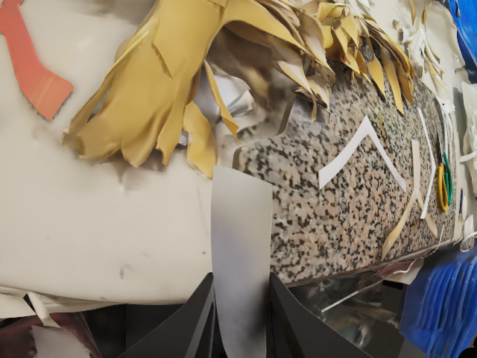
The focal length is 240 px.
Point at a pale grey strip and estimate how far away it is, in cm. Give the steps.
Position in the image: (245, 221)
Endpoints: (211, 261), (269, 261)
Size in pixels = 269 - 211 = 58 px
Real size ~ 2.7 cm
Distance from the camera = focal length * real size / size in pixels = 240 * 2.7 / 58 = 11.2 cm
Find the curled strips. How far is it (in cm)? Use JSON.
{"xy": [418, 38], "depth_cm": 39.0}
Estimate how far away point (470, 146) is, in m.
0.520
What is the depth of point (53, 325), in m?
0.150
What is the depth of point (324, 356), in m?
0.050
